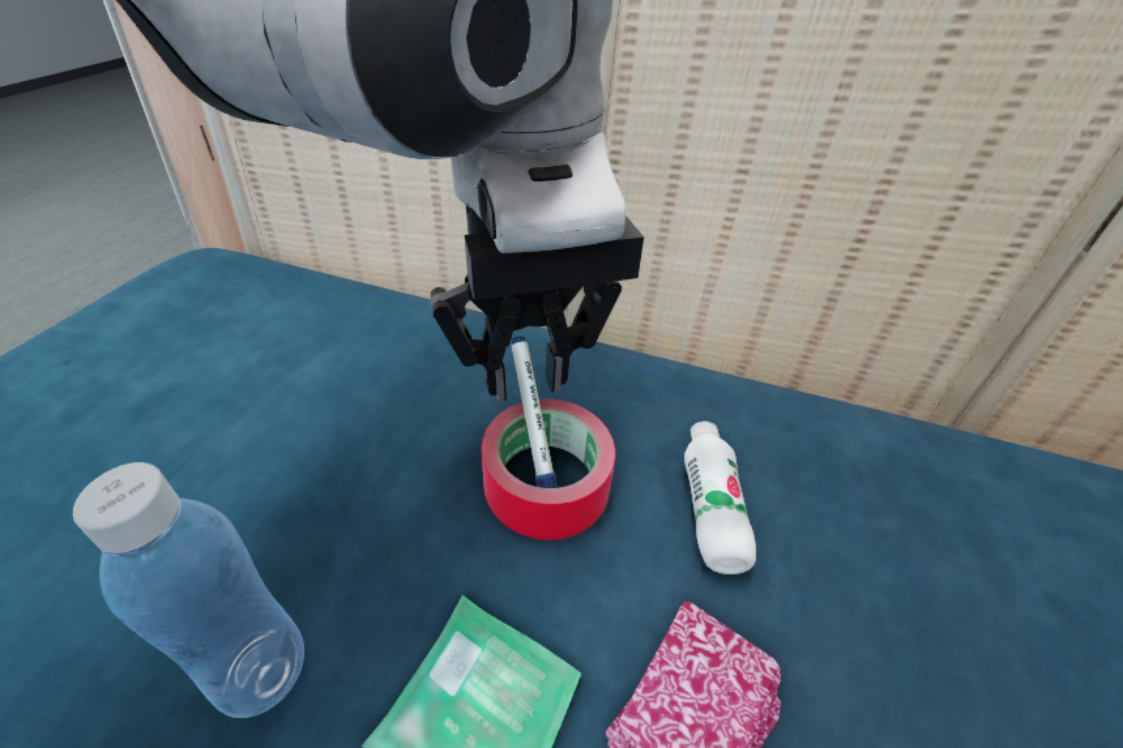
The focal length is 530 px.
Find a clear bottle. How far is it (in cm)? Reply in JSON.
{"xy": [163, 598], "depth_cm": 22.1}
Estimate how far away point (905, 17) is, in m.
0.418
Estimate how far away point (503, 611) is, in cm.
35.2
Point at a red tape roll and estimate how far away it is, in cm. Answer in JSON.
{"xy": [584, 436], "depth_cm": 42.5}
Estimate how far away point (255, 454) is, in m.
0.461
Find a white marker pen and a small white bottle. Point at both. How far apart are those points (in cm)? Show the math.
White marker pen: at (520, 351), depth: about 42.9 cm
Small white bottle: at (731, 545), depth: about 34.8 cm
Offset in the image plane: about 18.5 cm
Depth offset = 42.9 - 34.8 = 8.1 cm
Total distance = sqrt(offset in the image plane^2 + depth offset^2) = sqrt(18.5^2 + 8.1^2) = 20.2 cm
